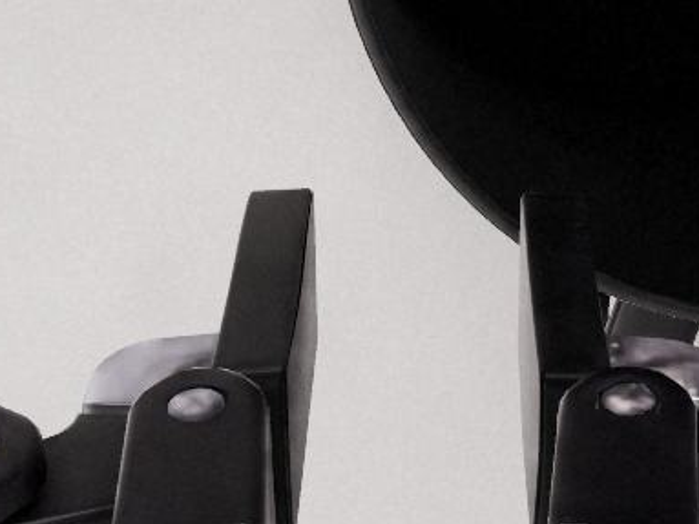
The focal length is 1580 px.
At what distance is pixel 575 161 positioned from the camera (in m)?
0.25

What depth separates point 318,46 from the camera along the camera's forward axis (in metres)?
0.29

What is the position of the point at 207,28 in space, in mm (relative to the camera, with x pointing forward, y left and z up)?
(287, 26, 42)

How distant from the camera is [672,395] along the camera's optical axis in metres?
0.14

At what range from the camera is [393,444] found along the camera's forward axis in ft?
1.06

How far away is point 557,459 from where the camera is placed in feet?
0.43

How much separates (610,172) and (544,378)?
0.11m

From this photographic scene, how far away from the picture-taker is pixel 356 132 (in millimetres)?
295

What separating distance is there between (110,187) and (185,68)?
2.8cm

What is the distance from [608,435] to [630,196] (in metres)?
0.11

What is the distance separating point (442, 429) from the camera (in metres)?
0.32

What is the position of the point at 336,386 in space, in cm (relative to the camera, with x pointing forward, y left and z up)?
(31.6, 0.2, -2.5)

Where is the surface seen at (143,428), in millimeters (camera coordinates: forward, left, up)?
(135, 17, -14)

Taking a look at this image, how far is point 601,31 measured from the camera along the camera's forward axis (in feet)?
0.92

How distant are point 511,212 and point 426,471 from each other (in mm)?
125

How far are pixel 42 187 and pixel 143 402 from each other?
0.551 feet

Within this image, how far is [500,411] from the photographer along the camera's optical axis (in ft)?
1.05
